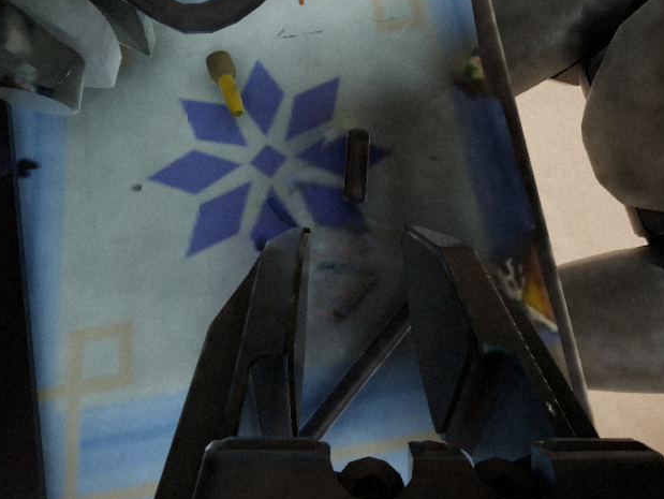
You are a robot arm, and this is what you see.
Is the spot at pixel [644, 364] in front of the spot at pixel [422, 358], as seen from the camera? (yes/no)
No.
how much further is the spot at pixel [638, 343] than the spot at pixel [660, 14] from the cam
[m] Answer in a sentence.
With the spot at pixel [660, 14] set to zero depth, the spot at pixel [638, 343] sits at 0.037 metres.
Is the spot at pixel [631, 170] nearer to the camera than the spot at pixel [440, 369], or the other way round? Answer in a sentence.
Of the spot at pixel [631, 170] and the spot at pixel [440, 369], the one nearer the lens is the spot at pixel [440, 369].
Distance of the spot at pixel [624, 377] from the lens? [m] Answer in a sentence.
From the viewpoint of this photo, the spot at pixel [624, 377] is 0.249 metres away.
Estimate, in the real 3D scene, the distance from the spot at pixel [638, 343] to the spot at pixel [624, 377]. [m] Answer in a sentence.
Measured point to point, the spot at pixel [638, 343] and the spot at pixel [624, 377] are 0.026 metres apart.
